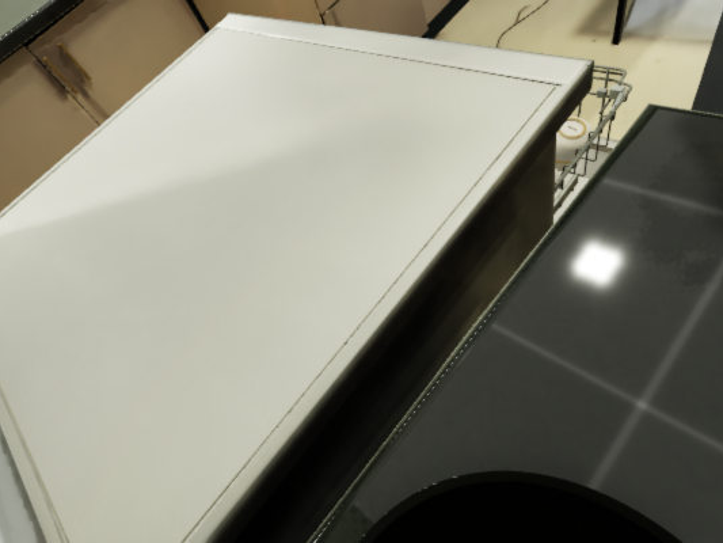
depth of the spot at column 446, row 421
27.0 centimetres.

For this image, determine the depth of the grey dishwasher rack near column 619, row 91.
68.2 centimetres.

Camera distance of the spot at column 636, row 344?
26.4 centimetres.

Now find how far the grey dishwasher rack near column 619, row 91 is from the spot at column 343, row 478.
65.7 centimetres.

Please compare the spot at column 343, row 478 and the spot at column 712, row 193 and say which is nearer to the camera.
The spot at column 712, row 193.

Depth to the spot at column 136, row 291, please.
43.3 centimetres.

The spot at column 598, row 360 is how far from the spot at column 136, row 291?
39.5 centimetres.

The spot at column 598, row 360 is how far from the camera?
26.5 centimetres.

